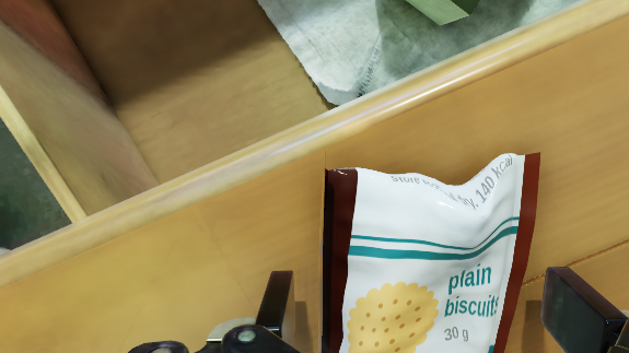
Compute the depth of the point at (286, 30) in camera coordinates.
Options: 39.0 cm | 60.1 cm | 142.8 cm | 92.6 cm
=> 39.0 cm
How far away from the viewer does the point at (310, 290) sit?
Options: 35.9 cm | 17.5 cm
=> 17.5 cm
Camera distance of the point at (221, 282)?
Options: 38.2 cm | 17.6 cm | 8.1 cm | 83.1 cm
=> 17.6 cm
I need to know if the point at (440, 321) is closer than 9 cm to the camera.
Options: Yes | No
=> No
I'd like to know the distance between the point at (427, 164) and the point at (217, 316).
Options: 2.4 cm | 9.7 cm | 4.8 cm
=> 9.7 cm
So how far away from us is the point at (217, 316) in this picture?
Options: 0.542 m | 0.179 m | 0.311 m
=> 0.179 m
